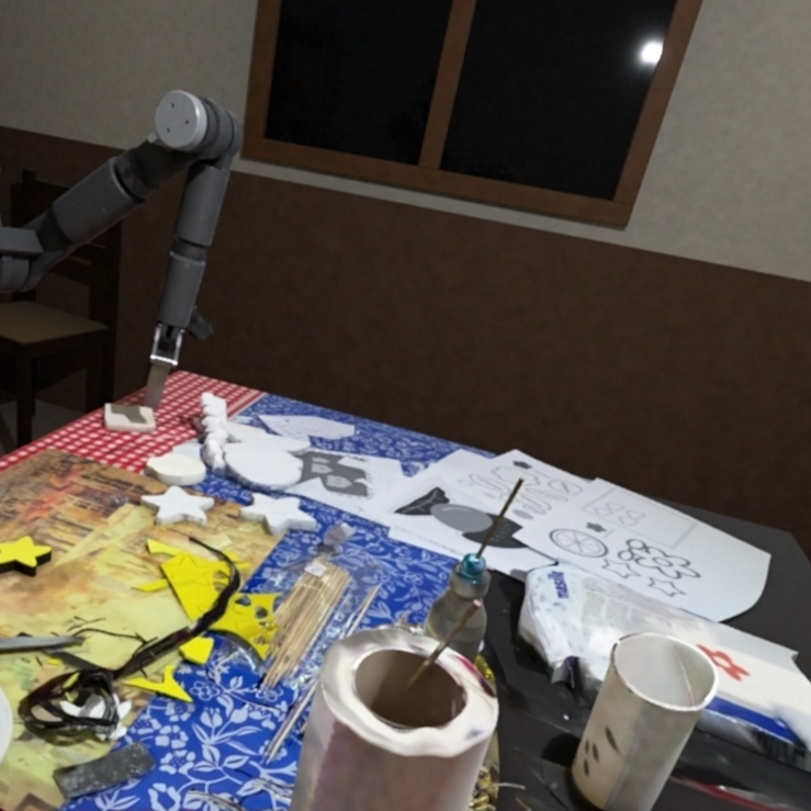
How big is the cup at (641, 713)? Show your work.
Physical size ≈ 13.1 cm
Edges: (596, 805), (678, 639)
Apparent size = √((678 - 596)² + (805 - 639)²) = 185 px
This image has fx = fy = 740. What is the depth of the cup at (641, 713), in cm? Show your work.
Depth = focal length × physical size / apparent size = 740 × 13.1 / 185 = 52.4 cm
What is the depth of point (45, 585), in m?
0.644
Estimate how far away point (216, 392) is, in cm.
118.0
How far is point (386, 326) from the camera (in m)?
2.468
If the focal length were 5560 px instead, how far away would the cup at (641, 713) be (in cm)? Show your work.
Depth = focal length × physical size / apparent size = 5560 × 13.1 / 185 = 393.7 cm
